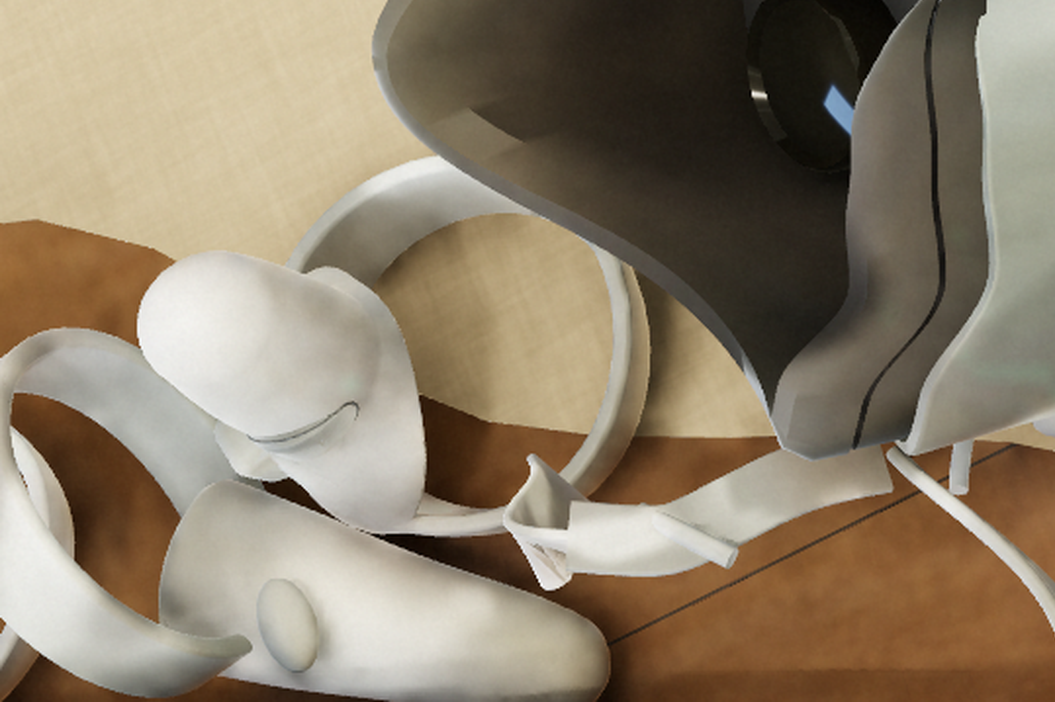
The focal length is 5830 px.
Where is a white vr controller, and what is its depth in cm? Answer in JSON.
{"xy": [298, 392], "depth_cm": 133.4}
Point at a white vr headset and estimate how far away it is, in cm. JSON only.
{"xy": [774, 83], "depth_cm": 136.6}
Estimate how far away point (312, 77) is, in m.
1.455
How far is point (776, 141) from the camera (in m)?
1.372
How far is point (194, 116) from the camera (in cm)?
146.2
